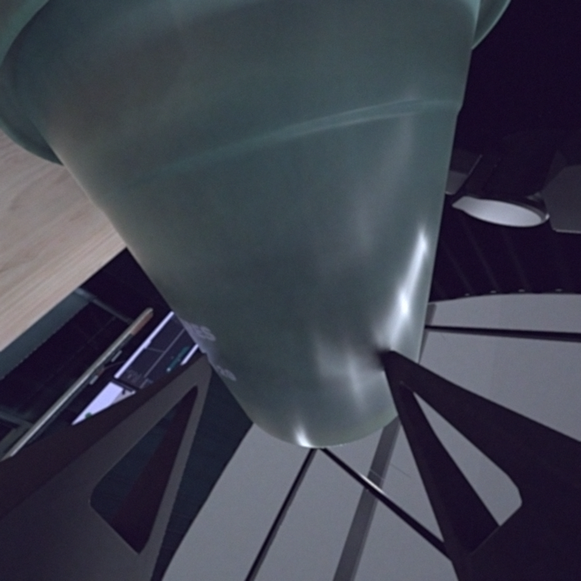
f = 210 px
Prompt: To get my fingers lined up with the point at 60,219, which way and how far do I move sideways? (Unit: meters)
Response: 0.212 left

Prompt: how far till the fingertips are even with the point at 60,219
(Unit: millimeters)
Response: 116

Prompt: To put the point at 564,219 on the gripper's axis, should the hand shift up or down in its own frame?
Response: up

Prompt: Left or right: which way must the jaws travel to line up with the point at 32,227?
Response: left

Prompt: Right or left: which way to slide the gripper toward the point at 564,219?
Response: right

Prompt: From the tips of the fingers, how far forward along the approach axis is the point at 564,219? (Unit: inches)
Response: 9.1

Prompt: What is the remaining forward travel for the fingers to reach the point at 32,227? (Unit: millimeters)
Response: 94

